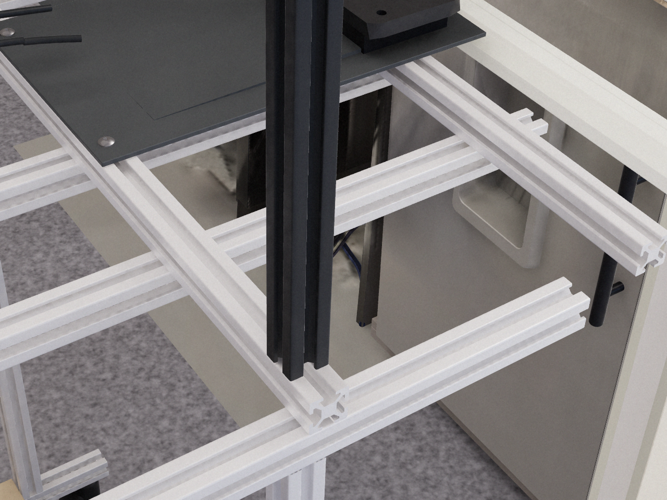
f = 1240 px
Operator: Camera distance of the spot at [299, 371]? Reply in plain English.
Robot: The image puts the spot at [299, 371] at a depth of 53 cm.
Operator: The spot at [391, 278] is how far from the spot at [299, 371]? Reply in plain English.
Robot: Between the spot at [299, 371] and the spot at [391, 278], the distance is 77 cm.
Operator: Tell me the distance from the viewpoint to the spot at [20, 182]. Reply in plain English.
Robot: Looking through the camera, the spot at [20, 182] is about 66 cm away.
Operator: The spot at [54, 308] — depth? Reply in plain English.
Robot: Seen from the camera, the spot at [54, 308] lies at a depth of 59 cm.
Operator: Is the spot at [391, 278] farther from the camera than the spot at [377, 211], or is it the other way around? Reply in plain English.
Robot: Comparing how far the spot at [391, 278] and the spot at [377, 211] are from the camera, the farther is the spot at [391, 278].
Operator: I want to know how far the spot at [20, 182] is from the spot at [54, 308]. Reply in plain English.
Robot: Going straight from the spot at [20, 182] to the spot at [54, 308] covers 10 cm.
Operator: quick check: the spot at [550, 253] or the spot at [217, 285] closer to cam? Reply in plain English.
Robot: Between the spot at [550, 253] and the spot at [217, 285], the one that comes first in depth is the spot at [217, 285].
